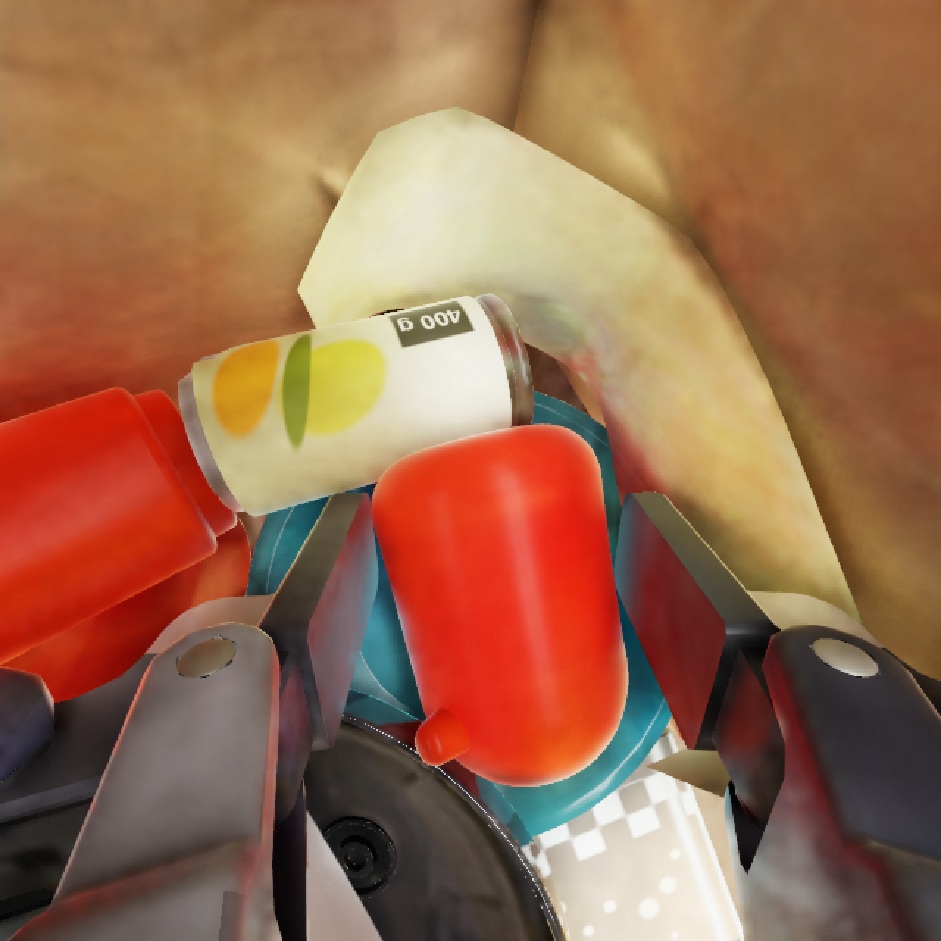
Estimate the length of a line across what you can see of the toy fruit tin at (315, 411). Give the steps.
Real span ≈ 5.6 cm
Opposite edges: (191, 447), (526, 351)
Span in pixels = sqrt((526 - 191)^2 + (447 - 351)^2) = 348 px
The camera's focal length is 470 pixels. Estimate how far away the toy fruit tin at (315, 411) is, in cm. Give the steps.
Distance from the camera = focal length * real span / span in pixels = 470 * 5.6 / 348 = 7.6 cm
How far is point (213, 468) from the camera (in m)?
0.073
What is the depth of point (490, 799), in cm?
8.2
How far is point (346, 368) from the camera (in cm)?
7.5
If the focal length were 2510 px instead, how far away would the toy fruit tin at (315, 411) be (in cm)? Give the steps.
Distance from the camera = focal length * real span / span in pixels = 2510 * 5.6 / 348 = 40.4 cm
